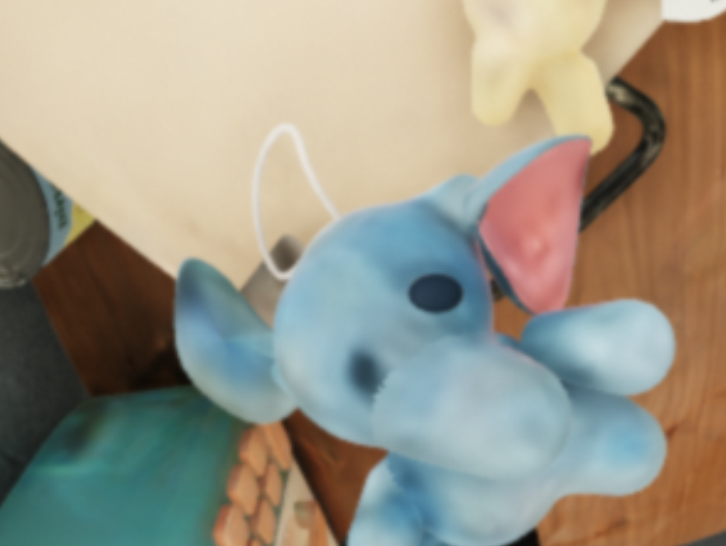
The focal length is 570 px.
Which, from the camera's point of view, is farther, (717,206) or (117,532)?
(717,206)

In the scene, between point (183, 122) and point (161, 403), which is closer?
point (183, 122)

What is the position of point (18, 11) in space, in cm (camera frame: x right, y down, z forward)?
(-8.0, -5.7, 10.4)

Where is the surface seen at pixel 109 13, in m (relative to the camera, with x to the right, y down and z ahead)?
(-0.055, -0.054, 0.105)

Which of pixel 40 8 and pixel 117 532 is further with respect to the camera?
pixel 117 532

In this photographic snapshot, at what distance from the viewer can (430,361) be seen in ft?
0.227

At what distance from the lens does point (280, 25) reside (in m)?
0.105

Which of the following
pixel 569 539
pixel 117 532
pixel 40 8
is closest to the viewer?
pixel 40 8

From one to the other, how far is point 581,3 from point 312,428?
0.815 ft

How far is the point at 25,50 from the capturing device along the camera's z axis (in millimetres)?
109

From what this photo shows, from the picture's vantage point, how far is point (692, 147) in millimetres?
208

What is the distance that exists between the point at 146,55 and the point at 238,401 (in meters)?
0.073

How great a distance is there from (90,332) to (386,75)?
0.738 ft

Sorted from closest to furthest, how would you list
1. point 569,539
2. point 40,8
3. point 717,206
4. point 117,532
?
point 40,8 → point 117,532 → point 717,206 → point 569,539

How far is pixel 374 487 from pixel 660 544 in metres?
0.352

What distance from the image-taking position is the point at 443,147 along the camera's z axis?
115 mm

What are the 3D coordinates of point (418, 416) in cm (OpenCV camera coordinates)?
(0.7, 1.8, 6.8)

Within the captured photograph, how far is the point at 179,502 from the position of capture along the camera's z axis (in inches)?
7.21

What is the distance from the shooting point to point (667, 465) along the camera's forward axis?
0.295 meters

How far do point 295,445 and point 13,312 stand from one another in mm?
159

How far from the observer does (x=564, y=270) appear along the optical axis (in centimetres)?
9.4

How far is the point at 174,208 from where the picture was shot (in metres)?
0.125

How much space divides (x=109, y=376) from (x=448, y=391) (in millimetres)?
262
